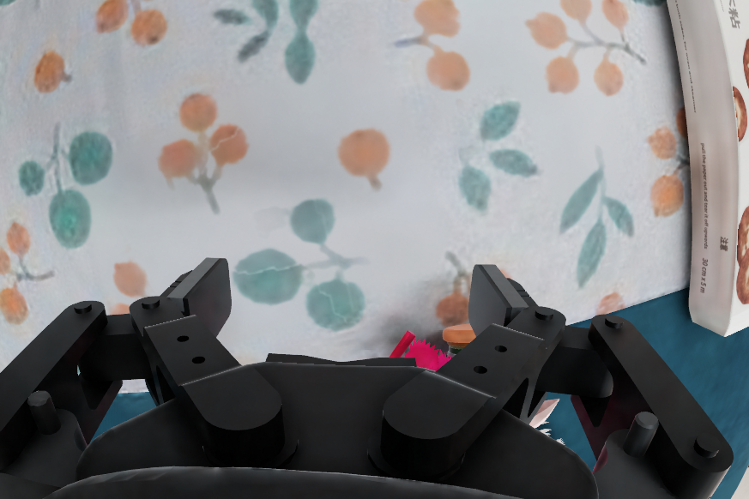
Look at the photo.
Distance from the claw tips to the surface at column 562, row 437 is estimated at 218 mm.
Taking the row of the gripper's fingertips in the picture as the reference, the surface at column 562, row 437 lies below it.
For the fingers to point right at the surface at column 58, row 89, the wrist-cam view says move up.
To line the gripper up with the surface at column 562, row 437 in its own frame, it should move 146 mm to the right and 149 mm down.
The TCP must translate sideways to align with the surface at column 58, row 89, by 175 mm to the left.
